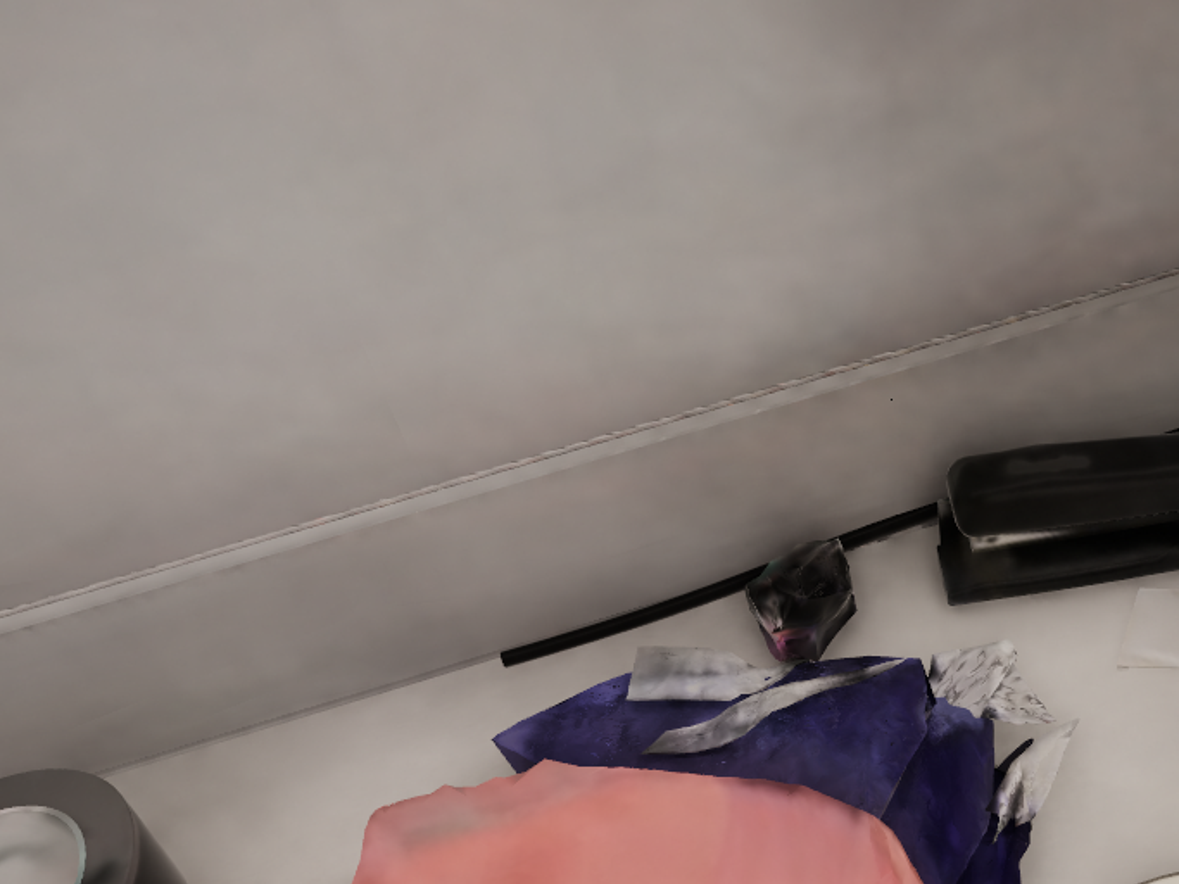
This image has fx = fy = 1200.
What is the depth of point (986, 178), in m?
0.497
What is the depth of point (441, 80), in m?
0.426
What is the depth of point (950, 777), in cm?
42.7
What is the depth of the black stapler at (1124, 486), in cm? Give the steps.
Actual size: about 6.1 cm
Edges: (1117, 438), (1138, 576)
Size in pixels = sqrt((1138 - 1117)^2 + (576 - 438)^2) = 140 px
Distance from the camera = focal length * actual size / size in pixels = 1200 * 6.1 / 140 = 52.3 cm
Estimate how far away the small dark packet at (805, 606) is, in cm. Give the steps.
Actual size: about 4.8 cm
Edges: (787, 554), (823, 654)
Size in pixels = sqrt((823 - 787)^2 + (654 - 554)^2) = 106 px
Distance from the camera = focal length * actual size / size in pixels = 1200 * 4.8 / 106 = 54.3 cm
